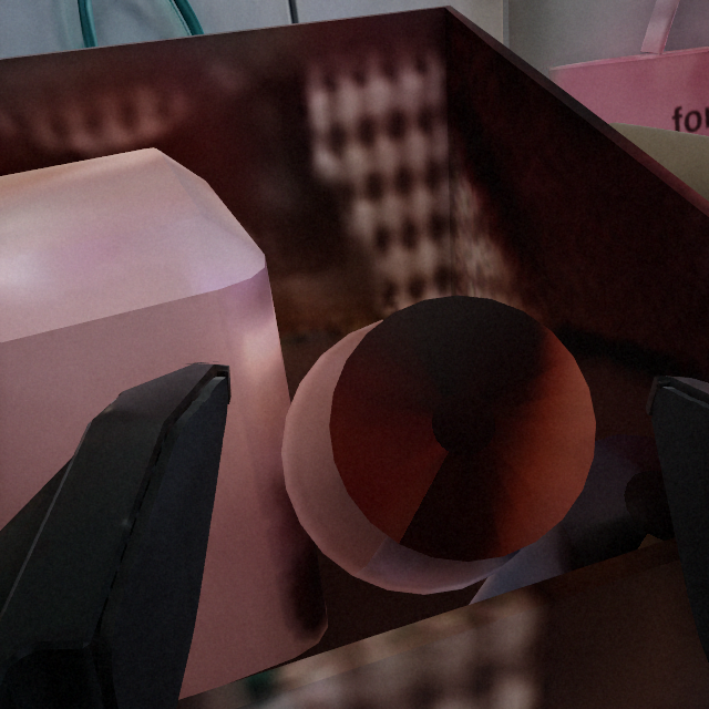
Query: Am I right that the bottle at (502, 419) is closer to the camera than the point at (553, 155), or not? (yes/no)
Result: Yes.
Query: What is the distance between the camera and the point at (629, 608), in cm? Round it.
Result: Approximately 12 centimetres.
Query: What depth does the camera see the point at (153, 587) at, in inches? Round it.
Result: Approximately 3 inches.
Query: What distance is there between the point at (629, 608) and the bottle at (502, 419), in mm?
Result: Approximately 36 millimetres.
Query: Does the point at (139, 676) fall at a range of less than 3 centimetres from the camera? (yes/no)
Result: No.
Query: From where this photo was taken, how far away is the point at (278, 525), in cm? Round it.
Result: Approximately 20 centimetres.
